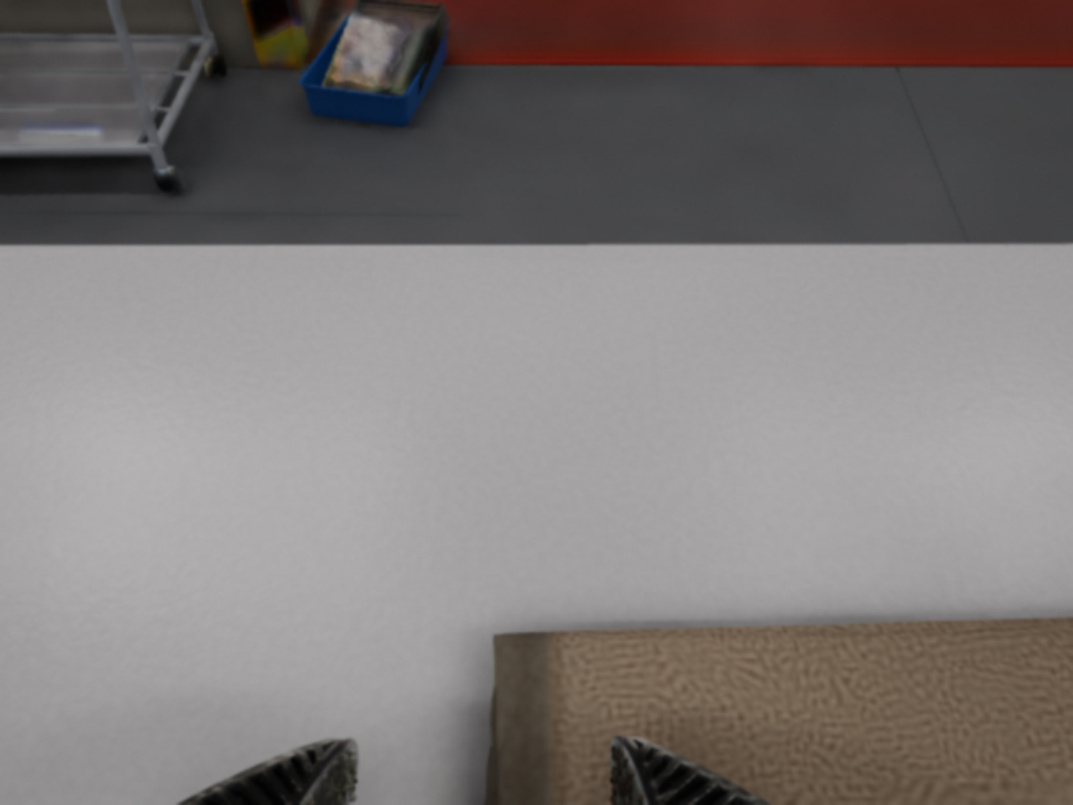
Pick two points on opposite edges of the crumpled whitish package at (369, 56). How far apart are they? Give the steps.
Real span ≈ 14.1 cm
Endpoints: (361, 85), (381, 17)
Span in the image = √((381 − 361)² + (85 − 17)²) = 71 px
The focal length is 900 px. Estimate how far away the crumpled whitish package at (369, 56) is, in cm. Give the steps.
Distance = focal length × real span ÷ span in the image = 900 × 14.1 ÷ 71 = 178.7 cm
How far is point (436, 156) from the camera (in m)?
1.666
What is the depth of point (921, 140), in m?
1.687
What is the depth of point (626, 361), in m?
0.260
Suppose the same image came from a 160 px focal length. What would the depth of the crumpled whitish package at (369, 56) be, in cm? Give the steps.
Distance = focal length × real span ÷ span in the image = 160 × 14.1 ÷ 71 = 31.8 cm
